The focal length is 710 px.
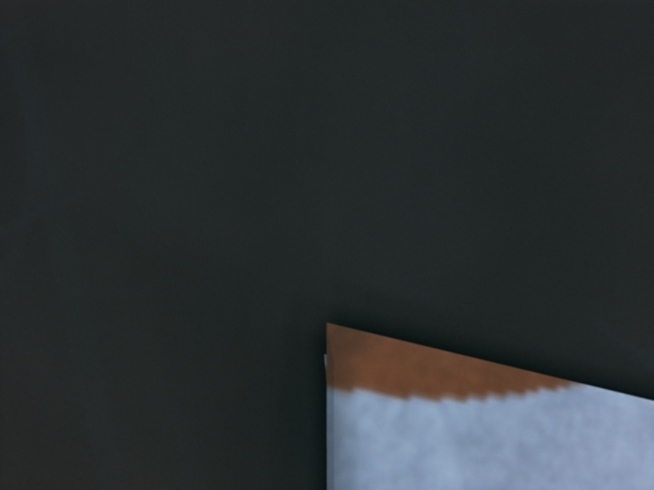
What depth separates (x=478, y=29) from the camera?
13.3cm

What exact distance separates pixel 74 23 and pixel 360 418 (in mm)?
92

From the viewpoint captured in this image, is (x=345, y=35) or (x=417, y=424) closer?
(x=417, y=424)

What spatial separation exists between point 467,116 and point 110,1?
0.237 feet

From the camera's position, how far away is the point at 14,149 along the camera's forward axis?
0.13 metres

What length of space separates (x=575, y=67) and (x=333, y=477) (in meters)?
0.09

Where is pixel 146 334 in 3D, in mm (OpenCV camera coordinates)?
(-32, 16, 126)

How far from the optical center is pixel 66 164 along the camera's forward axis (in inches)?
5.18

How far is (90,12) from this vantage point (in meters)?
0.14

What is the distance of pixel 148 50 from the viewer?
13.5 centimetres

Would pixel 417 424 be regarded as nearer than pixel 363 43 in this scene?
Yes

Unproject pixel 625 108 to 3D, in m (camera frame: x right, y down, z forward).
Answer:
(0.055, -0.025, 0.130)

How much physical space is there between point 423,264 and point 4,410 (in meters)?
0.08

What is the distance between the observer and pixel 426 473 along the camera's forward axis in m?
0.11

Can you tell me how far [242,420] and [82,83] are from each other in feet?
0.23

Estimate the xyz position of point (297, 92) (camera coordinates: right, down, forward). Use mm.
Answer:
(-5, -29, 133)

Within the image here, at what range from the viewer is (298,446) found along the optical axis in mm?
122

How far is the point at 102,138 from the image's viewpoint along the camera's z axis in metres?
0.13

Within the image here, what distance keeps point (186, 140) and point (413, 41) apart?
0.05 m

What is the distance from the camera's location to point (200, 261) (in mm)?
128
